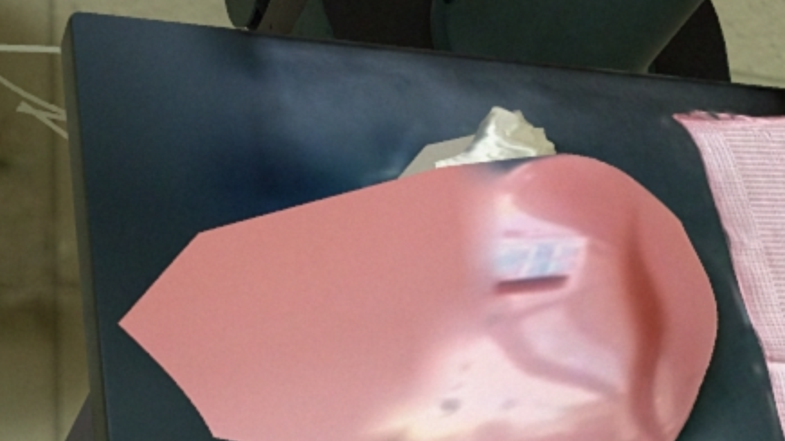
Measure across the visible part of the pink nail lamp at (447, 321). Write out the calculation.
Physical size ≈ 26.9 cm
Endpoints: (132, 307), (716, 333)
Size in the image = √((716 − 132)² + (333 − 307)²) = 585 px
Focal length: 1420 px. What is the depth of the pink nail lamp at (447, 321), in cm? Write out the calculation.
Distance from the camera = focal length × physical size / size in the image = 1420 × 26.9 / 585 = 65.3 cm
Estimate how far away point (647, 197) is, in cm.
69.3
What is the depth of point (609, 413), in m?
0.654
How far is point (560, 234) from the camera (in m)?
0.660
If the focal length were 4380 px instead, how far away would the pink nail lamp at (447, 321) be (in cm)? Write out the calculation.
Distance from the camera = focal length × physical size / size in the image = 4380 × 26.9 / 585 = 201.4 cm
